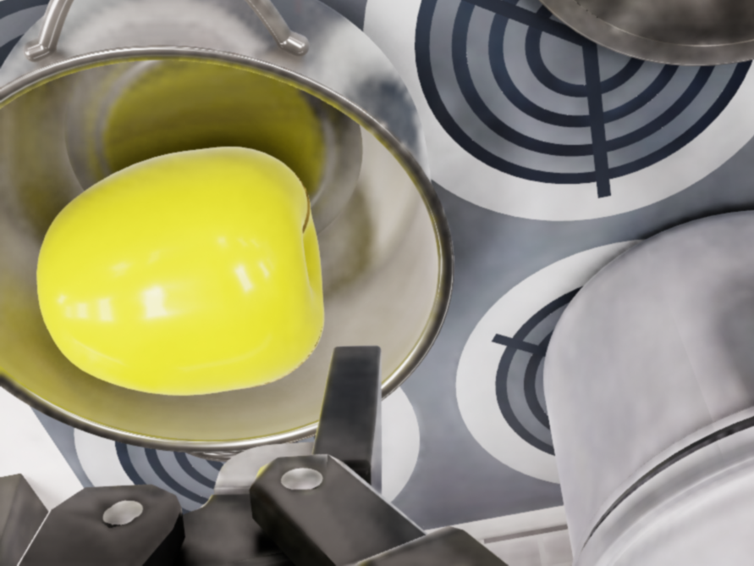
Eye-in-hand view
What's the camera's distance to the spot at pixel x=470, y=91 in centimeters?
Answer: 27.8 cm
Quick check: fingertips to the spot at pixel x=564, y=353, along the approach axis, how far in centimeters?
Answer: 13.1 cm
The spot at pixel x=470, y=91, left of the hand or right of it?
Answer: Left
